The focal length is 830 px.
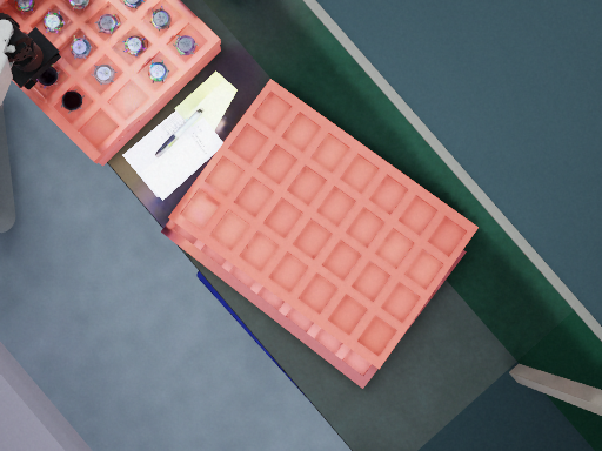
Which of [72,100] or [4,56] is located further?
[72,100]

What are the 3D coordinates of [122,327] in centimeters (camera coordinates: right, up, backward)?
(-54.5, -31.1, -254.6)

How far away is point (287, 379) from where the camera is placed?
255.1cm

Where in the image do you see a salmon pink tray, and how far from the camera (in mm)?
(100, 133), 1732 mm

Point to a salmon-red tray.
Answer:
(325,241)

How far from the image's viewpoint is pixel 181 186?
1.80 m

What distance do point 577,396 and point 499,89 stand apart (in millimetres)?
527

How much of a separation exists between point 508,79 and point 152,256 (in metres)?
1.51

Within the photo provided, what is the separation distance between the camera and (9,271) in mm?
2548

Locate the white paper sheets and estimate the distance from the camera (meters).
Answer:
[173,163], 1.803 meters

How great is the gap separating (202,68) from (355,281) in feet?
1.88

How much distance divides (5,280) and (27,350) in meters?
0.23

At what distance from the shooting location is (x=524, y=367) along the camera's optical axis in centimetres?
174.2

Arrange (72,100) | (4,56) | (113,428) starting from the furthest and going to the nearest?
(113,428), (72,100), (4,56)

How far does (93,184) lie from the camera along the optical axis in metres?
2.58

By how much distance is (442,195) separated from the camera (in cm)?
182.0

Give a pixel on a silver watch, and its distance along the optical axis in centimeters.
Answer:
(108, 20), 173.8 centimeters

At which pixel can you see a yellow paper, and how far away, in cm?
(218, 96), 181.7 cm

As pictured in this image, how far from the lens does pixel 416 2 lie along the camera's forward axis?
1.33 m

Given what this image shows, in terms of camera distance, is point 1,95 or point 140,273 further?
point 140,273

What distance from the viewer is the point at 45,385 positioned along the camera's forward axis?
8.287 ft

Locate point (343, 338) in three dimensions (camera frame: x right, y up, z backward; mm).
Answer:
(89, -236, -1733)
